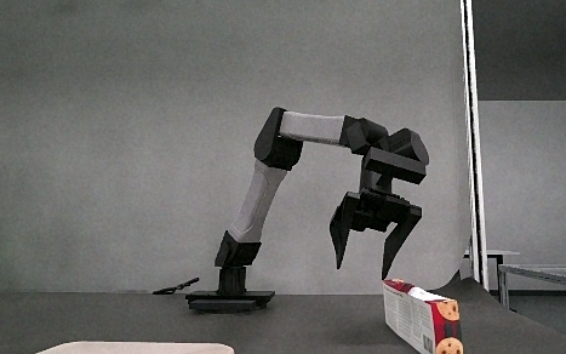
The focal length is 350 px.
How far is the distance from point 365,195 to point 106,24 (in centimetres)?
119.2

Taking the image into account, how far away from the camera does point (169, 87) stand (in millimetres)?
1242

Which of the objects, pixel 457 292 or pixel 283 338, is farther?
pixel 457 292

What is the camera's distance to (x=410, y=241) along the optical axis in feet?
3.280

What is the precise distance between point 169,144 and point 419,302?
948mm

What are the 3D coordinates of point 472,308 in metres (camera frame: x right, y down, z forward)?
(0.461, 0.319, 0.790)

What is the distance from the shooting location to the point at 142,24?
4.258 ft

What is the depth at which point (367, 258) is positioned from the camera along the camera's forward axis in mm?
1024

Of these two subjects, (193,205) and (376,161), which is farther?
(193,205)

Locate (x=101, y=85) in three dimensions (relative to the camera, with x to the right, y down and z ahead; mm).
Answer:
(-573, -301, 1295)

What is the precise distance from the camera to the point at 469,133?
1.004m

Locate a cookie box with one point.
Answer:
[430, 325]

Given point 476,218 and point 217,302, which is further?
point 476,218

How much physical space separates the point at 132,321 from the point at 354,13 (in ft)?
3.461

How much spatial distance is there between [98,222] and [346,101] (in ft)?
2.808

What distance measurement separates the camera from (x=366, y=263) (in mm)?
1022

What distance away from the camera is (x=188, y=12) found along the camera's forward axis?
1271mm

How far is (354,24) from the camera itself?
114.3 cm
